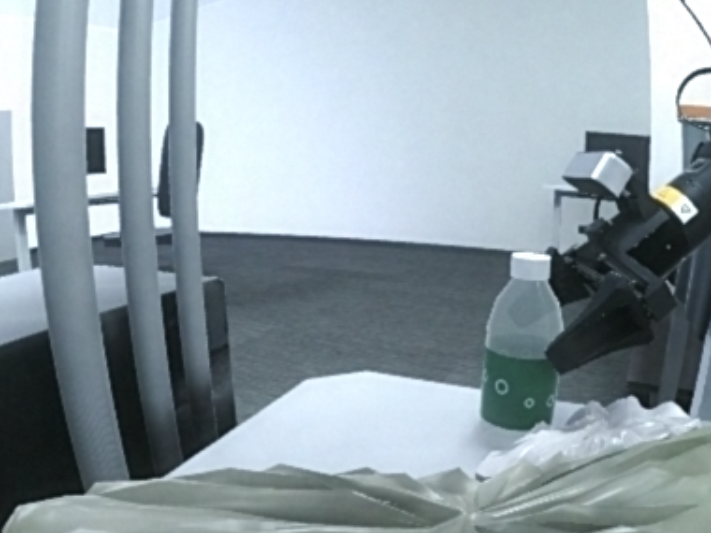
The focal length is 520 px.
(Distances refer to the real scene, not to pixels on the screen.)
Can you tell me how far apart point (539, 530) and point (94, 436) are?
0.309m

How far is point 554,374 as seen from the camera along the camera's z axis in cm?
37.3

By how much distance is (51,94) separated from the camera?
29.4 cm

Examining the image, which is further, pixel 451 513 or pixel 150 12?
pixel 150 12

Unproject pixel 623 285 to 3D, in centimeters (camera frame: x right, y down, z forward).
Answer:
(17.1, 0.9, 30.3)

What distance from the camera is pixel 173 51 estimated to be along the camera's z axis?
40.0cm

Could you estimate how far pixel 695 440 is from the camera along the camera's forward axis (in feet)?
0.924

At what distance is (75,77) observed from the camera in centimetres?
30.3

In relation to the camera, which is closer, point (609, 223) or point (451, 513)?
point (451, 513)

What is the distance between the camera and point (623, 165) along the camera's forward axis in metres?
0.316

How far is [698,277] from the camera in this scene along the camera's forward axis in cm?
70.5

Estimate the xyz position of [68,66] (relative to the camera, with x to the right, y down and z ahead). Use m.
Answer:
(-0.190, -0.138, 0.297)

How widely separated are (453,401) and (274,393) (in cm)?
143.9

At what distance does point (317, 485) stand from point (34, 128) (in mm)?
291

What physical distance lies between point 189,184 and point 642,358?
187.7cm

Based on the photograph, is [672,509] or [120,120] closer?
[672,509]

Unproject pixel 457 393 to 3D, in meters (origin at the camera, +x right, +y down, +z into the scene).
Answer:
(0.103, 0.128, 0.510)

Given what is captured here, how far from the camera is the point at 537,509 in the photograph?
0.798 feet

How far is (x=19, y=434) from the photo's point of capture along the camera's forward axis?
13.43 inches

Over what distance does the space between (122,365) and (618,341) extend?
16.23 inches

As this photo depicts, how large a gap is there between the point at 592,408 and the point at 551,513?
5.98 inches
